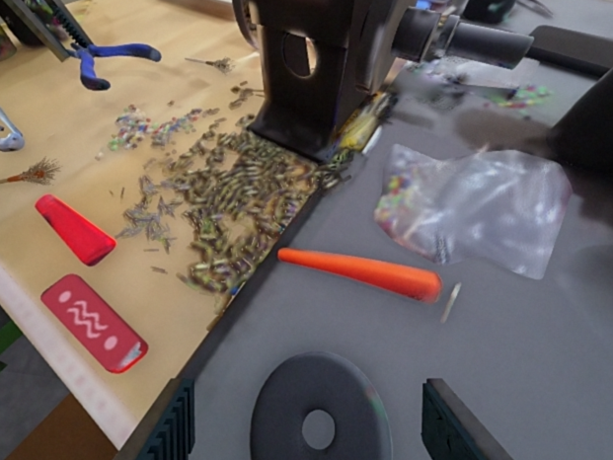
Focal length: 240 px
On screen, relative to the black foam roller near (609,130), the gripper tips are lower.
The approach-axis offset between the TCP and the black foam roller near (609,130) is 0.086m.
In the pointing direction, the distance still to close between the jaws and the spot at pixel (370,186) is 0.110m.
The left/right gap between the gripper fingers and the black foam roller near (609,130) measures 0.218m right.
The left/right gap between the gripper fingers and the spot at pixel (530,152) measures 0.197m right.
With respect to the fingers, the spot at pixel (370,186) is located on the right.
